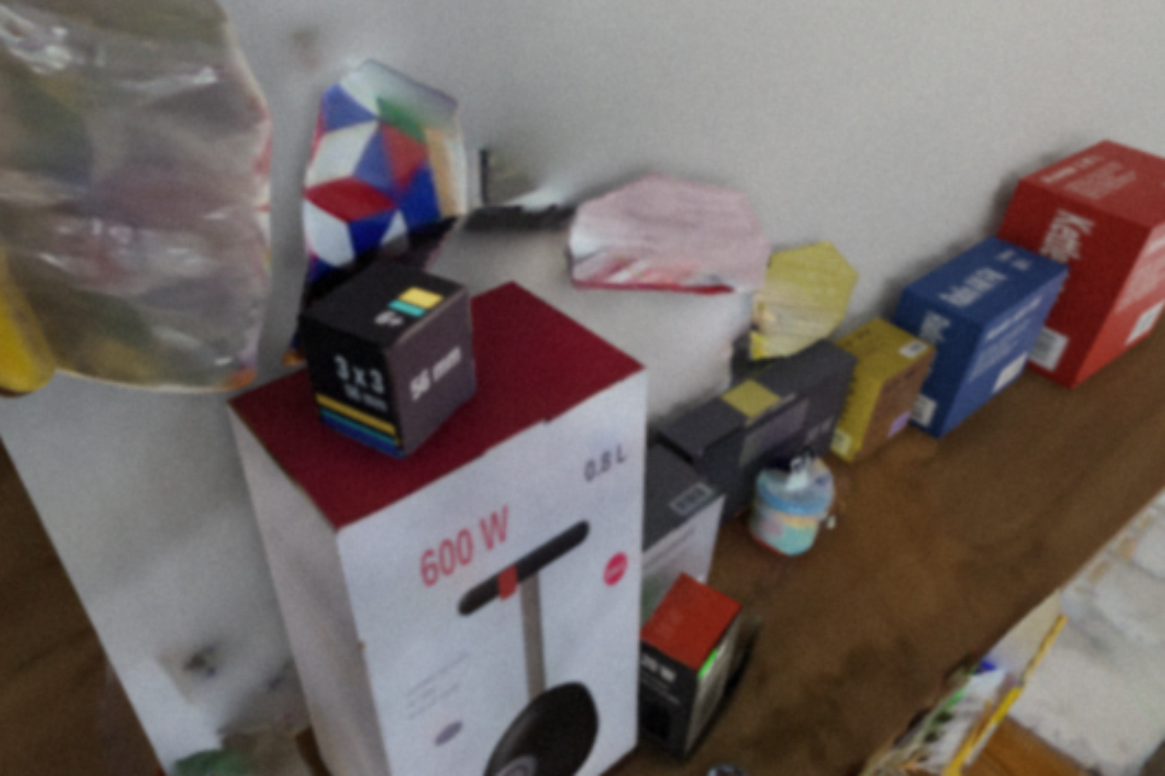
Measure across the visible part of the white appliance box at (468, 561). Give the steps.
True size ≈ 22.2 cm
Endpoints: (281, 612), (641, 516)
Size in the image = √((641 − 281)² + (612 − 516)²) = 373 px
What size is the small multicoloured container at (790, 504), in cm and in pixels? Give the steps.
True size ≈ 8.2 cm
Endpoints: (765, 463), (815, 538)
Size in the image = √((815 − 765)² + (538 − 463)²) = 90 px
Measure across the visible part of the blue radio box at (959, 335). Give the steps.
True size ≈ 23.2 cm
Endpoints: (917, 428), (1004, 239)
Size in the image = √((1004 − 917)² + (428 − 239)²) = 208 px
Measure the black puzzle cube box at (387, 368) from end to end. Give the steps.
True size ≈ 9.8 cm
Endpoints: (380, 259), (393, 456)
Size in the image = √((393 − 380)² + (456 − 259)²) = 197 px
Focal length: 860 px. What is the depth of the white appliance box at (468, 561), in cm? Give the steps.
Distance from the camera = focal length × true size ÷ size in the image = 860 × 22.2 ÷ 373 = 51.2 cm
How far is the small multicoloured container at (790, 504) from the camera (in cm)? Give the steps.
Distance from the camera = focal length × true size ÷ size in the image = 860 × 8.2 ÷ 90 = 78.4 cm
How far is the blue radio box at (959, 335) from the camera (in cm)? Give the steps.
Distance from the camera = focal length × true size ÷ size in the image = 860 × 23.2 ÷ 208 = 95.9 cm
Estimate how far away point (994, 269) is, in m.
0.907
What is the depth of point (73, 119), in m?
0.336
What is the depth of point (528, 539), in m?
0.458
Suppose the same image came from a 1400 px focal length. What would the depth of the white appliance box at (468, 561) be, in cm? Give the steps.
Distance from the camera = focal length × true size ÷ size in the image = 1400 × 22.2 ÷ 373 = 83.3 cm
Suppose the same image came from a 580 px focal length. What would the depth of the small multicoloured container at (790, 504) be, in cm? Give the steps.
Distance from the camera = focal length × true size ÷ size in the image = 580 × 8.2 ÷ 90 = 52.8 cm
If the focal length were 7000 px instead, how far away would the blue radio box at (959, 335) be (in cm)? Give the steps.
Distance from the camera = focal length × true size ÷ size in the image = 7000 × 23.2 ÷ 208 = 780.8 cm
